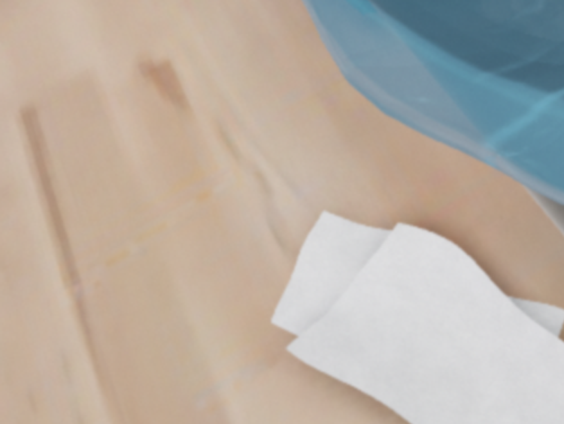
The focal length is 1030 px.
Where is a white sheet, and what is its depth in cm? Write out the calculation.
Position in the image: (493, 421)
Edge pixels: (409, 423), (513, 304)
Size in pixels = √((513 - 409)² + (423 - 304)²) = 158 px
Real size ≈ 5.4 cm
Distance = focal length · real size / size in pixels = 1030 · 5.4 / 158 = 35.2 cm
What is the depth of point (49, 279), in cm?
44.1
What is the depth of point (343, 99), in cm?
44.3
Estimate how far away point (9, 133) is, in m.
0.500
